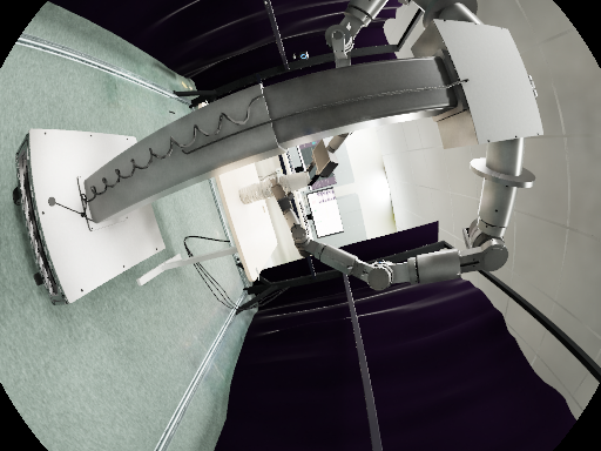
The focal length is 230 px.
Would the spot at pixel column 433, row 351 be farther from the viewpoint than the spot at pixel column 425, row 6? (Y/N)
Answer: Y
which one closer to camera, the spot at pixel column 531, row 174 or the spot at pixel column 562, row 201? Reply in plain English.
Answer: Comparing the spot at pixel column 531, row 174 and the spot at pixel column 562, row 201, the smaller distance from the camera belongs to the spot at pixel column 531, row 174.
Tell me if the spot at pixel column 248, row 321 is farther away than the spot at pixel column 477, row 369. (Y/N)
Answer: Y
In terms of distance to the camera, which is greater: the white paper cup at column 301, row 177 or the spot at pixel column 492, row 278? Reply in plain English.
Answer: Of the white paper cup at column 301, row 177 and the spot at pixel column 492, row 278, the one with the larger depth is the spot at pixel column 492, row 278.
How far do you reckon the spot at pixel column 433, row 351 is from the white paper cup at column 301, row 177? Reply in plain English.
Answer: The straight-line distance between the spot at pixel column 433, row 351 and the white paper cup at column 301, row 177 is 146.7 cm.
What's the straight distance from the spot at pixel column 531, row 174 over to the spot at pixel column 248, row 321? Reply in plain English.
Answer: The real-world distance between the spot at pixel column 531, row 174 and the spot at pixel column 248, row 321 is approximately 261.5 cm.
